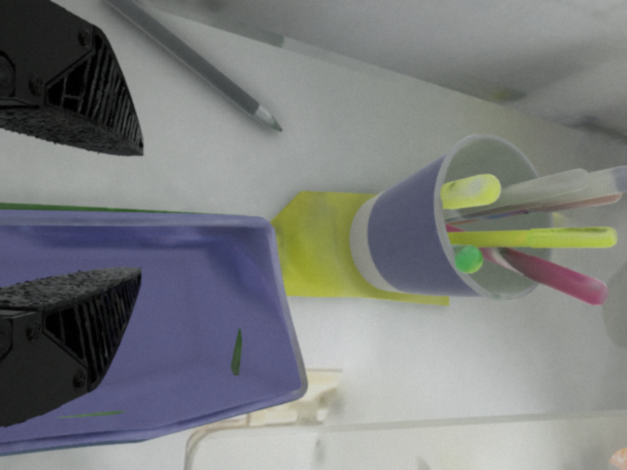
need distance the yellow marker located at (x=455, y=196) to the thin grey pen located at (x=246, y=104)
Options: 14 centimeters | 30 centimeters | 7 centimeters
14 centimeters
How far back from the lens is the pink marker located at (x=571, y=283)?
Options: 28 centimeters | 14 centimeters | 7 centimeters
28 centimeters
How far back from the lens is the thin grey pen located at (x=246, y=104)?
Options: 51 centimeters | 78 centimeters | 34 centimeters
34 centimeters
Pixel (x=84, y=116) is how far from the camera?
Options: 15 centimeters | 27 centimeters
15 centimeters
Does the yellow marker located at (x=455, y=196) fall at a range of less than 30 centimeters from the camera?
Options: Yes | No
Yes
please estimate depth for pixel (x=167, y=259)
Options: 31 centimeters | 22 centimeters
31 centimeters
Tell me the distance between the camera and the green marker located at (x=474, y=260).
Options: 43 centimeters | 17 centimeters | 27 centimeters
27 centimeters
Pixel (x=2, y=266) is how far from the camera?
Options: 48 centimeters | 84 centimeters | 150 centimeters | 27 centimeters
27 centimeters
